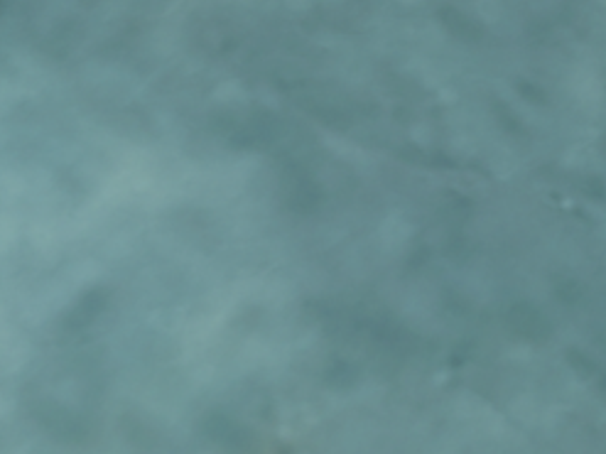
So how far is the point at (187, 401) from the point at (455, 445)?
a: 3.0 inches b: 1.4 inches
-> b: 1.4 inches
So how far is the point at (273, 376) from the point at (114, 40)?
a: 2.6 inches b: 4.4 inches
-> a: 2.6 inches
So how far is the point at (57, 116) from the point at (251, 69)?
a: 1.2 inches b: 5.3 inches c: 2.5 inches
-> a: 1.2 inches
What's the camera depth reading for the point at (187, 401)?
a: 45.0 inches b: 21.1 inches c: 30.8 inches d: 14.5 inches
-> d: 14.5 inches
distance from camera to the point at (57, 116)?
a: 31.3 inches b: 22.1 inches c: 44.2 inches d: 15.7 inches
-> d: 15.7 inches
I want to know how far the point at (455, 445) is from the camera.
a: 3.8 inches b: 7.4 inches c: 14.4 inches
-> c: 14.4 inches
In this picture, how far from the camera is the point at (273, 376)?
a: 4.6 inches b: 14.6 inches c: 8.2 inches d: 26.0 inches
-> b: 14.6 inches
